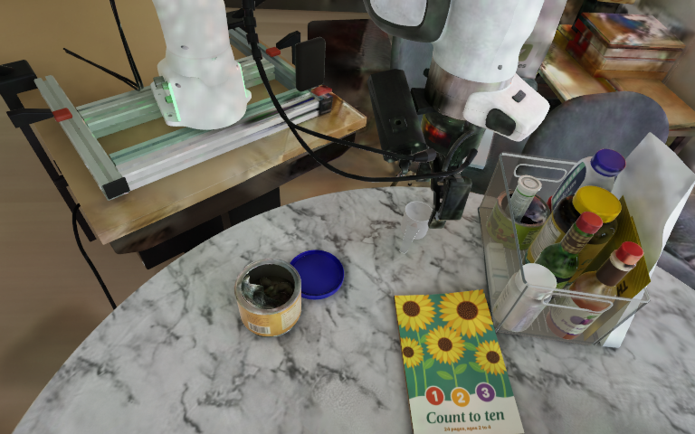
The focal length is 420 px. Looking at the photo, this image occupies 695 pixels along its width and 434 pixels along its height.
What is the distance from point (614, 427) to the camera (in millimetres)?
515

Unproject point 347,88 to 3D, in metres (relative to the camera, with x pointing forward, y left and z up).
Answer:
(1.782, 0.002, 0.549)

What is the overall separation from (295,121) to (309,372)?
22.36 inches

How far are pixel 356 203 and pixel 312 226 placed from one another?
9.3 centimetres

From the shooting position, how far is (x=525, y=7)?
36.0 cm

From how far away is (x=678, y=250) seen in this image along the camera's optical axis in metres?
1.116

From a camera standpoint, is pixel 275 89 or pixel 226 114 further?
pixel 275 89

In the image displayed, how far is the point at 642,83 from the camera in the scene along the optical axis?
172.8 cm

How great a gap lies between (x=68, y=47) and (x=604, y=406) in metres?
1.369

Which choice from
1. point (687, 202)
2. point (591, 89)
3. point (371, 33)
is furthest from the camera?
point (371, 33)

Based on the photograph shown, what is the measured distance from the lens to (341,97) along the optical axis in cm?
180.9

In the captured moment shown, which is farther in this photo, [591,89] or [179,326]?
[591,89]

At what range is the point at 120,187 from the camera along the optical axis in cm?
73.4

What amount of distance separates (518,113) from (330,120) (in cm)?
58.8

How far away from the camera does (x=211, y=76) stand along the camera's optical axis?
754 mm

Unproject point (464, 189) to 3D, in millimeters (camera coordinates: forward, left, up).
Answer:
(482, -135, 32)

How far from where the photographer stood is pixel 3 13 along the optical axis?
118.8 centimetres

